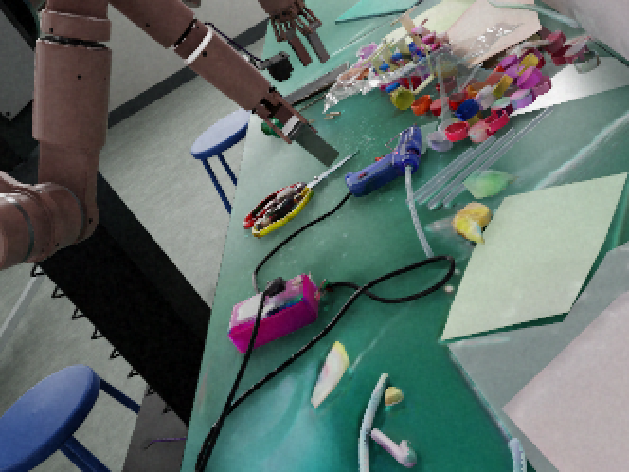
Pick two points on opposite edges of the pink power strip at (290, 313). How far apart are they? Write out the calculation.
Actual span ≈ 4.5 cm
Opposite edges: (281, 292), (298, 329)
Span in pixels = sqrt((298 - 281)^2 + (329 - 292)^2) = 41 px
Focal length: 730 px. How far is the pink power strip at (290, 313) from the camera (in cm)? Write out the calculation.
Depth = focal length * actual span / span in pixels = 730 * 4.5 / 41 = 80.1 cm
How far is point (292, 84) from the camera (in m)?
1.599
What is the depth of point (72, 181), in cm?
70.8
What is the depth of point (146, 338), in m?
1.309
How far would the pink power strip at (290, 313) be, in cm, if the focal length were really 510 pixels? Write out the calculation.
Depth = focal length * actual span / span in pixels = 510 * 4.5 / 41 = 56.0 cm
